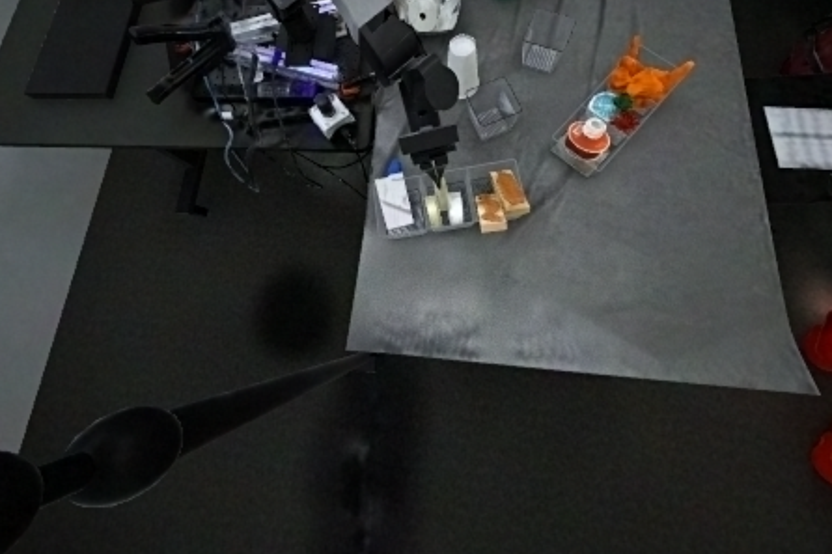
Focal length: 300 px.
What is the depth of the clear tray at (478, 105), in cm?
67.5
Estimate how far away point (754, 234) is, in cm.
66.3
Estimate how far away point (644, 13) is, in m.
0.80
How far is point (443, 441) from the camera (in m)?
1.27
